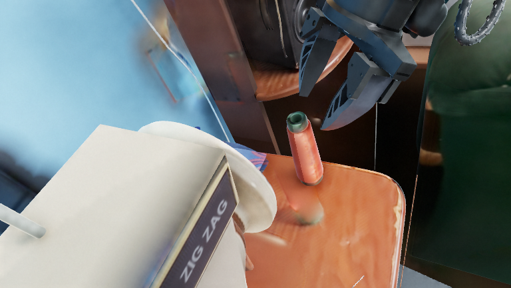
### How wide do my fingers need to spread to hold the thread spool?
~3.0 cm.

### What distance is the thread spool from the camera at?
~33.5 cm.

